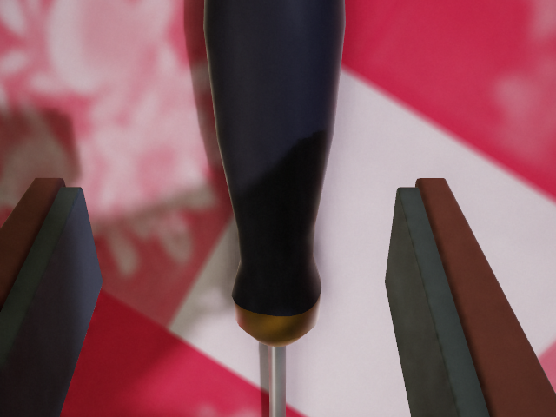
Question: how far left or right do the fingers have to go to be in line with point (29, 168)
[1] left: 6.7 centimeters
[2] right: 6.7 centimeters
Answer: 1

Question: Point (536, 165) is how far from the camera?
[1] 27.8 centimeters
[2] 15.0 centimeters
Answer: 2

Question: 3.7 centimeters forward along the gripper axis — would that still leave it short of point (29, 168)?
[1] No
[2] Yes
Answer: 2

